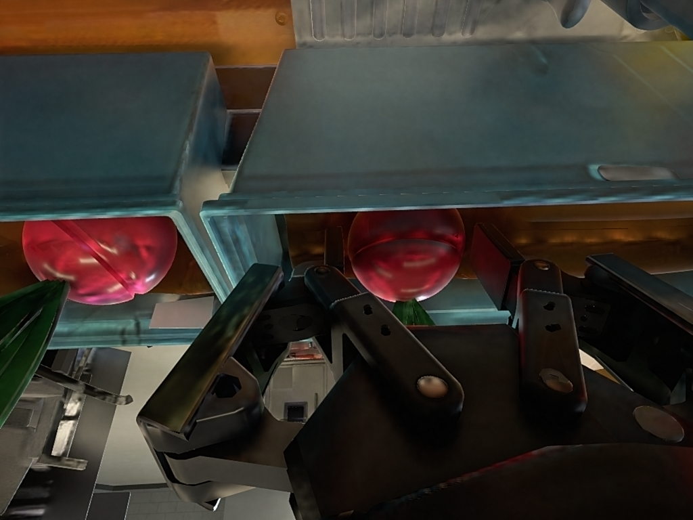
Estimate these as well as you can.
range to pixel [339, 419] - 3 in.
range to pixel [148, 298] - 8 in.
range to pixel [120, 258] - 5 in.
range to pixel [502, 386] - 3 in.
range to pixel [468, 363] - 3 in.
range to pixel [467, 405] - 3 in.
